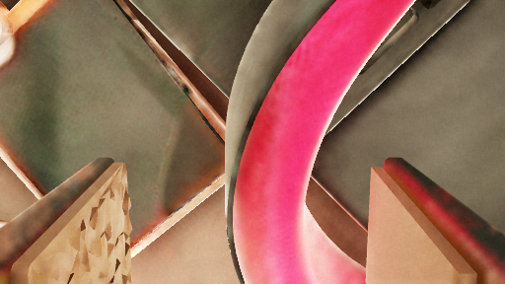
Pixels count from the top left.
Prompt: How far is the spot at <19, 14> in front of your fingers, counting only the direction they point? (Unit: inches) Leave out the unit.
Response: 2.6

Prompt: How far is the spot at <223, 37> in front of your fingers, counting only the direction they point? (Unit: inches) Leave out the unit.
Response: 1.7

Prompt: How far is the spot at <155, 1> in front of your fingers, counting only the direction they point? (Unit: inches) Leave out the unit.
Response: 1.7

Prompt: Give me the side offset to the spot at <223, 37>, measured from the fingertips. (Unit: inches)
Response: left: 0.3

Prompt: Is the gripper more to the left than the spot at <19, 14> is? (Y/N)
Response: N.

